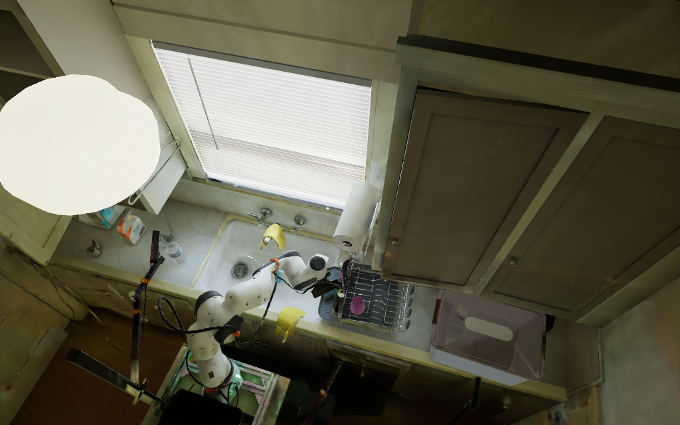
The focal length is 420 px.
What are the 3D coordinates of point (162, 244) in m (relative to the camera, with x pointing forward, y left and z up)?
(2.413, 1.017, -0.181)

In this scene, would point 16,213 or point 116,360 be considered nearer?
point 16,213

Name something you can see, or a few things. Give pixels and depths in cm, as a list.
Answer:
- window blind [312, 129]: 178.2 cm
- dish drying rack [363, 267]: 226.3 cm
- cabinet door [433, 241]: 160.4 cm

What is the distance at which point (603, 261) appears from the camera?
57.28 inches

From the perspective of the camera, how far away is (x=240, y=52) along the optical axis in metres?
1.537

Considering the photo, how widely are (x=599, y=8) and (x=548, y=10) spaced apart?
0.124 m

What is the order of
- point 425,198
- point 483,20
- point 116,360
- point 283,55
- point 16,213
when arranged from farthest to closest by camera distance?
point 116,360 → point 16,213 → point 283,55 → point 425,198 → point 483,20

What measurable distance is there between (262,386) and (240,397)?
0.115m

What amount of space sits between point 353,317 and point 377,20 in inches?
55.56

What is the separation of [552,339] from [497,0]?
168.0 cm

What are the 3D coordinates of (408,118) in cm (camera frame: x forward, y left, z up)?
(117.1, -19.1, 26.1)

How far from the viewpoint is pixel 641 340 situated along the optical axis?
1.517m

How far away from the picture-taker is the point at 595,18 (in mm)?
1138

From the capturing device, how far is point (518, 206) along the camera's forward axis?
133.3cm

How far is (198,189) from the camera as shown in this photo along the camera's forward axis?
2.435 meters

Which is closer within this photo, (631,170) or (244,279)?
(631,170)

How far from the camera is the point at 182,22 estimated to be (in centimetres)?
150.2

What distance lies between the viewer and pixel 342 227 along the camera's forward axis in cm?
174.9
